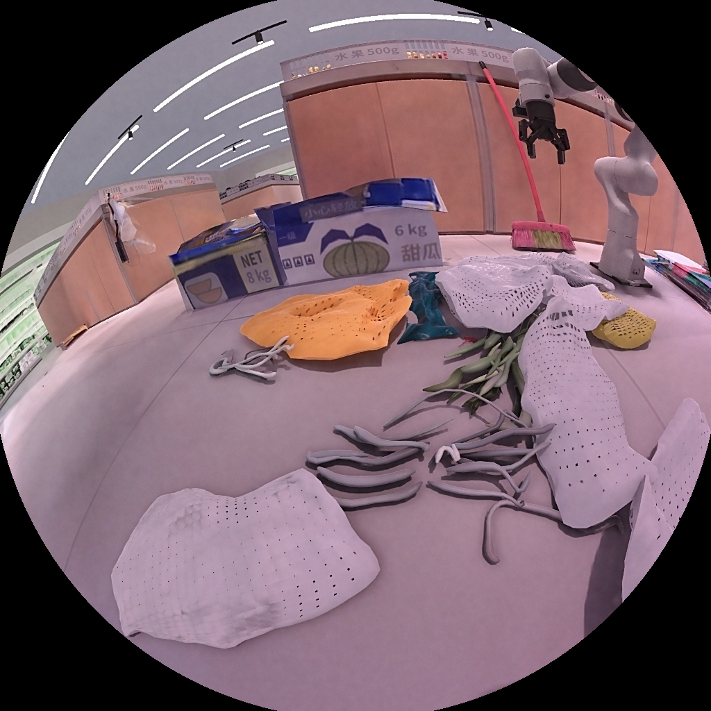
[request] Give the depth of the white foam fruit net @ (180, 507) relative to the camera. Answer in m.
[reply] About 0.166 meters
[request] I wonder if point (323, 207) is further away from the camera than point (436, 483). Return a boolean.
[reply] True
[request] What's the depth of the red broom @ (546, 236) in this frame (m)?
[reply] About 0.664 meters
